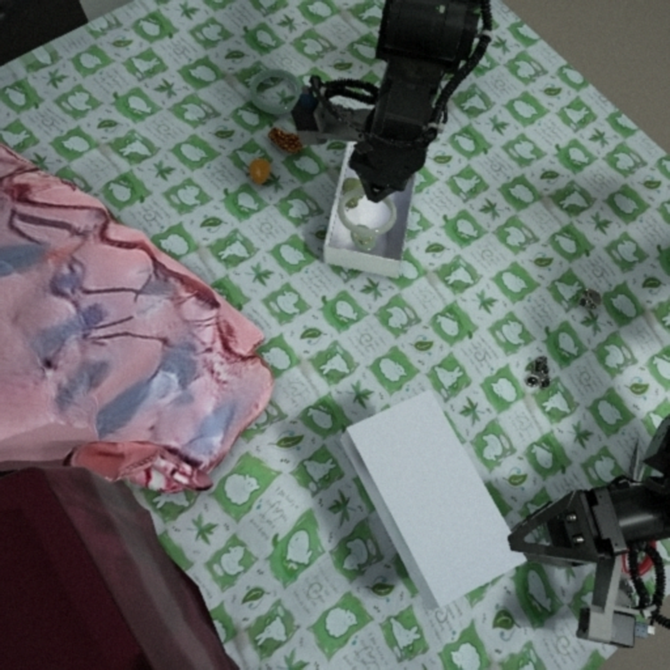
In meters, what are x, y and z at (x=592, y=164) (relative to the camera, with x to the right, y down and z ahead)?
(0.349, -0.232, 1.073)

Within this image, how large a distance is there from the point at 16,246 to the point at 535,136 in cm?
69.1

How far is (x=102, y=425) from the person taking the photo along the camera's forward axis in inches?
34.53

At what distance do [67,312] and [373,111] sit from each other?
0.42 m

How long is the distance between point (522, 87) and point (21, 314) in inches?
28.88

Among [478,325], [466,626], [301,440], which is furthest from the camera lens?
[478,325]

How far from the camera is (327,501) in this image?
88.4 cm

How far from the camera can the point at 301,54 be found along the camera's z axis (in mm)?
1107

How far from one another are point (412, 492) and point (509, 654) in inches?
9.11

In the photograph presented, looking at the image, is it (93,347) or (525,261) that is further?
(525,261)

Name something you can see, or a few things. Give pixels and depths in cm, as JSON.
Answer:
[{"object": "pale jade bangle", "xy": [391, 221], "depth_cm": 91.8}, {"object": "black stone jewelry", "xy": [534, 380], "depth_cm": 94.7}, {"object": "white box lid", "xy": [423, 508], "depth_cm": 75.6}, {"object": "green jade bangle", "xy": [263, 105], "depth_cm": 105.6}, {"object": "brown beaded jewelry", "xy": [284, 140], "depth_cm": 103.6}]

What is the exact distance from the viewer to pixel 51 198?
974 mm

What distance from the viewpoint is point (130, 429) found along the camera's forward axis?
0.88 metres

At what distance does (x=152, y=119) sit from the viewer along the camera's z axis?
1.05 m

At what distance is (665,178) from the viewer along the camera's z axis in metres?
1.07

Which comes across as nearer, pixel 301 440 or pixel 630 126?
pixel 301 440

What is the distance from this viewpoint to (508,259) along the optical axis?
1.01 m

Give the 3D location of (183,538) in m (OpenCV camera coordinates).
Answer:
(-0.163, 0.220, 0.854)
